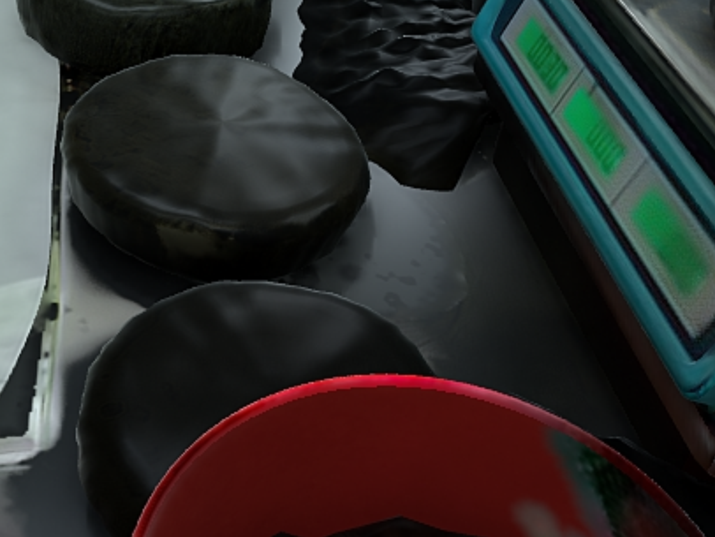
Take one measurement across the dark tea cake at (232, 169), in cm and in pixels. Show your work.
Real size: about 18.2 cm
Edge pixels: (65, 169), (369, 169)
Size in the image = 369 - 65 = 304 px
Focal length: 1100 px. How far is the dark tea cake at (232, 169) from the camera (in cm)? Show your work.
Distance = focal length * real size / size in the image = 1100 * 18.2 / 304 = 65.9 cm
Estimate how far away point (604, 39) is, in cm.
60.2
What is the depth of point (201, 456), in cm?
30.8
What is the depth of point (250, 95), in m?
0.70
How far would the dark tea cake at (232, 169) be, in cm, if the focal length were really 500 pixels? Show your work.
Distance = focal length * real size / size in the image = 500 * 18.2 / 304 = 29.9 cm
